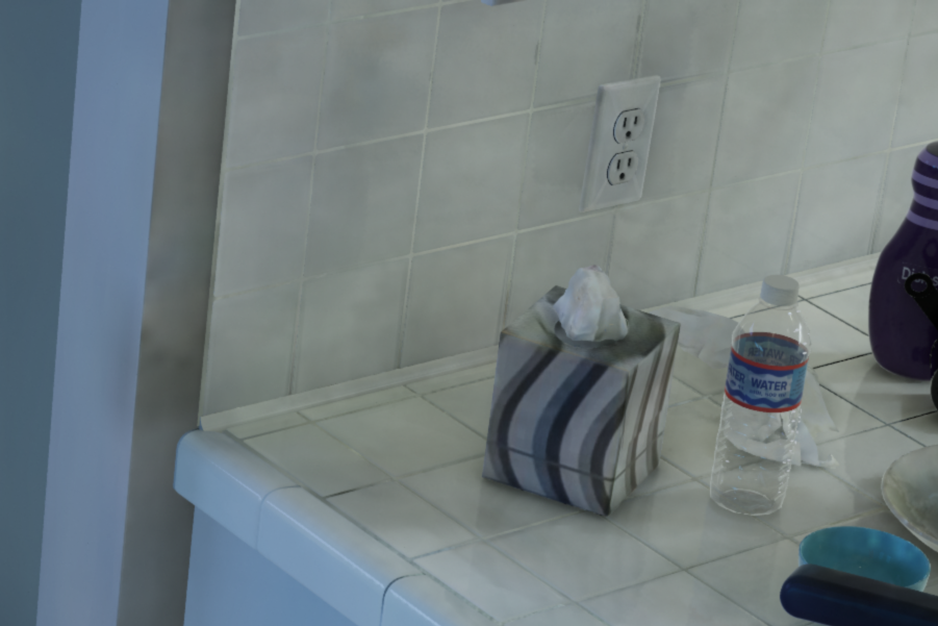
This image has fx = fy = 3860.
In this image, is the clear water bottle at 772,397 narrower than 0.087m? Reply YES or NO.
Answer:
YES
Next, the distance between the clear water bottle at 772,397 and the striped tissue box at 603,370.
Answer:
around 0.14m
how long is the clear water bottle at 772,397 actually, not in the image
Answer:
around 0.18m
